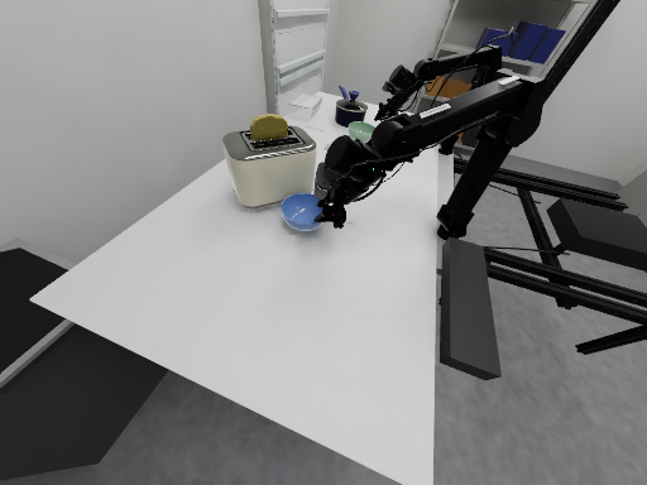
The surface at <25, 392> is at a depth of 52.4 cm.
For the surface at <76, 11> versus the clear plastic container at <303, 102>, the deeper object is the clear plastic container at <303, 102>.
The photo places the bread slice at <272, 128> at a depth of 59.7 cm.
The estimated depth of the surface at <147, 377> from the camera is 89.2 cm.
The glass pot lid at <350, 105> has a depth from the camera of 109.2 cm.
